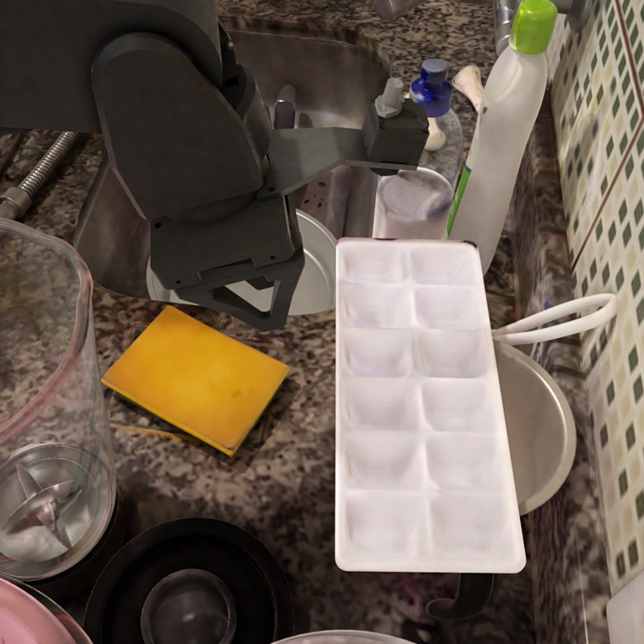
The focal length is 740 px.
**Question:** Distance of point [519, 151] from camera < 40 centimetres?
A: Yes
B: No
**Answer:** B

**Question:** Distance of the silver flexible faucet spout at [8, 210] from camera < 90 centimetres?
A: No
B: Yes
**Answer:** B

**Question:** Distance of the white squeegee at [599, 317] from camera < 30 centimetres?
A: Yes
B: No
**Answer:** B

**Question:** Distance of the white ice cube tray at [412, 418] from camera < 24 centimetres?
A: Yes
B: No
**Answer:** B

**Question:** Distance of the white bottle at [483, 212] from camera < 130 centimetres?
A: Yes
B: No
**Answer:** A

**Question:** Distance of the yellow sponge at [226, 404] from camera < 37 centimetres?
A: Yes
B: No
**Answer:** B

